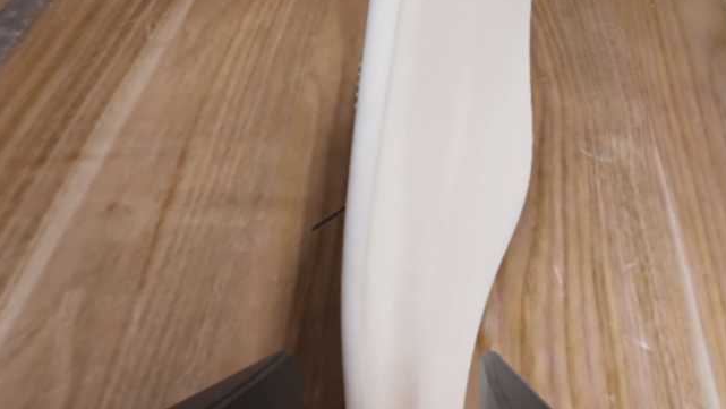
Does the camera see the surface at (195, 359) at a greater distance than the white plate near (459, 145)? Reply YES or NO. YES
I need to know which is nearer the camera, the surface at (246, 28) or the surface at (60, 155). the surface at (60, 155)
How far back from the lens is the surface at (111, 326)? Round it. 25 cm
